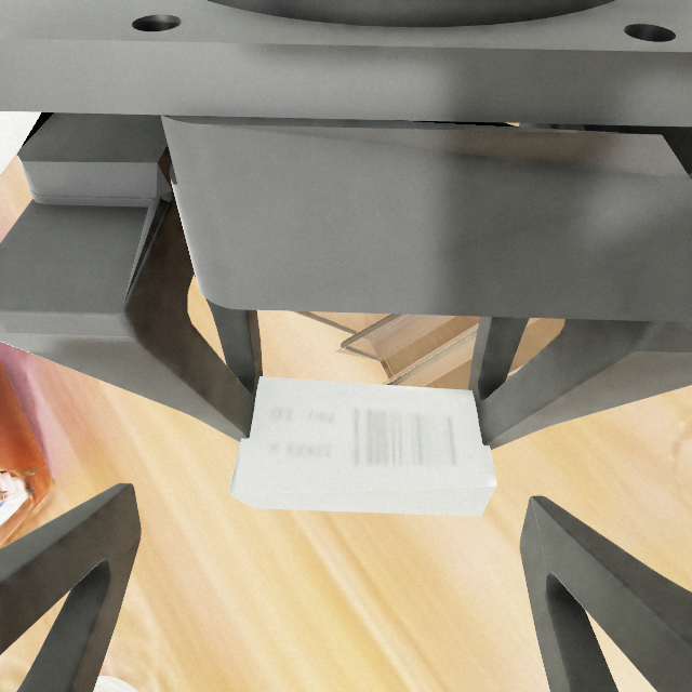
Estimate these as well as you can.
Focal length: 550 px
1. Could you estimate how far the small box near (395, 442) is from the camera?
[A] 124mm
[B] 242mm
[C] 473mm
[A] 124mm
2. Next: depth of pixel (333, 478) minus depth of pixel (145, 336).
[A] 83mm
[B] 144mm
[C] 48mm
[C] 48mm
3. Is pixel (181, 345) less than 200mm away from where the picture was taken?
[A] Yes
[B] No
[A] Yes
